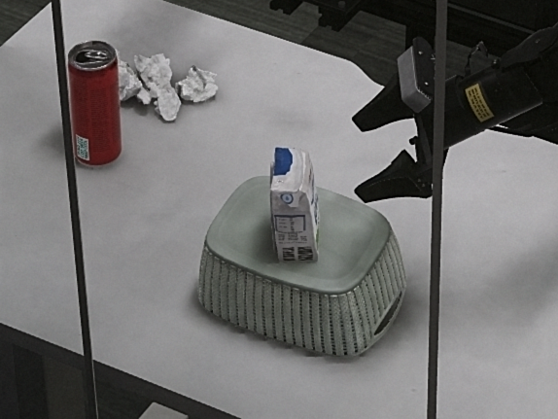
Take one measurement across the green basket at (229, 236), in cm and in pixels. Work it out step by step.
Actual span ≈ 22.3 cm
Opposite edges: (206, 236), (403, 296)
Apparent span = √((403 − 206)² + (296 − 236)²) = 206 px
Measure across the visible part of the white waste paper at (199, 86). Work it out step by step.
Actual span ≈ 4.2 cm
Opposite edges: (182, 79), (215, 92)
Apparent span = √((215 − 182)² + (92 − 79)²) = 35 px
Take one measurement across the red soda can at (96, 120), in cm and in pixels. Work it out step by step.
Actual span ≈ 15.1 cm
Opposite edges: (91, 40), (99, 167)
Apparent span = √((99 − 91)² + (167 − 40)²) = 127 px
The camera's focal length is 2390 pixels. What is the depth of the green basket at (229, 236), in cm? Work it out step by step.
Distance = focal length × actual span ÷ apparent span = 2390 × 22.3 ÷ 206 = 258.7 cm
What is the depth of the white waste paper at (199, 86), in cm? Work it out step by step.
Distance = focal length × actual span ÷ apparent span = 2390 × 4.2 ÷ 35 = 286.8 cm
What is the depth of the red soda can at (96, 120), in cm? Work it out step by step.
Distance = focal length × actual span ÷ apparent span = 2390 × 15.1 ÷ 127 = 284.2 cm
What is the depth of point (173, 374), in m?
2.515
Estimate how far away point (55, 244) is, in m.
2.676
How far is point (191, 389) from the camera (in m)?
2.498
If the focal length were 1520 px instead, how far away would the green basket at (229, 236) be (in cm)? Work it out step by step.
Distance = focal length × actual span ÷ apparent span = 1520 × 22.3 ÷ 206 = 164.5 cm
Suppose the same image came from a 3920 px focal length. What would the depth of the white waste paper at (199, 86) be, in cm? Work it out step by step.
Distance = focal length × actual span ÷ apparent span = 3920 × 4.2 ÷ 35 = 470.4 cm
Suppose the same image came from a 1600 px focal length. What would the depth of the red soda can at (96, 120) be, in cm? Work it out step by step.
Distance = focal length × actual span ÷ apparent span = 1600 × 15.1 ÷ 127 = 190.2 cm
